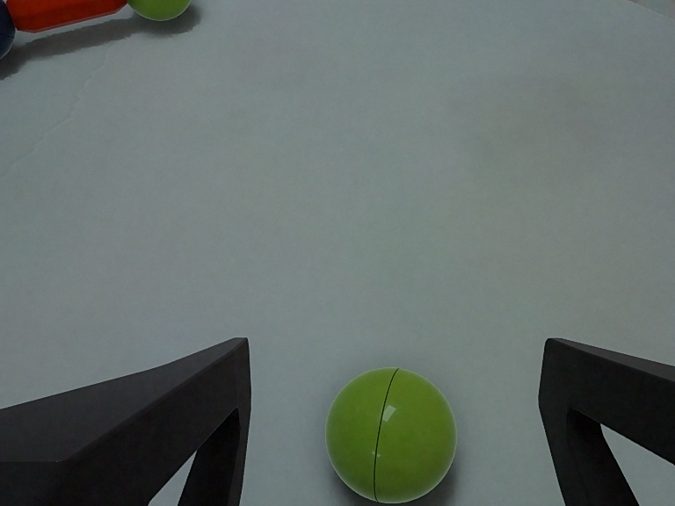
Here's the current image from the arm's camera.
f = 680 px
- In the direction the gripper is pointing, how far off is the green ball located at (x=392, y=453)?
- It's 2.5 centimeters.
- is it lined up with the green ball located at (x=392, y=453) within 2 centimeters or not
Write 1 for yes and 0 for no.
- 0
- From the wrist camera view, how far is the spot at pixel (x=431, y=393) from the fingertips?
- Distance is 5.1 centimeters.
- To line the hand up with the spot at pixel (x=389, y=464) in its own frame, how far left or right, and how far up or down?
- Shift 0.2 centimeters to the right and 4.1 centimeters down.
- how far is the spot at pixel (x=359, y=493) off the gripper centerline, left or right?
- Estimate: 0.5 centimeters to the left.
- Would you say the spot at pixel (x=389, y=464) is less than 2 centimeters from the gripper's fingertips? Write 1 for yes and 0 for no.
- 0
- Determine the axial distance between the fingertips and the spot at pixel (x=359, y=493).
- 2.9 centimeters ahead.
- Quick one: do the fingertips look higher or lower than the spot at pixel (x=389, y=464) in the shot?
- In the shot, the fingertips appear higher than the spot at pixel (x=389, y=464).
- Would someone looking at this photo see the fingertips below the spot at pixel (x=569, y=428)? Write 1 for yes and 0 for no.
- 0.
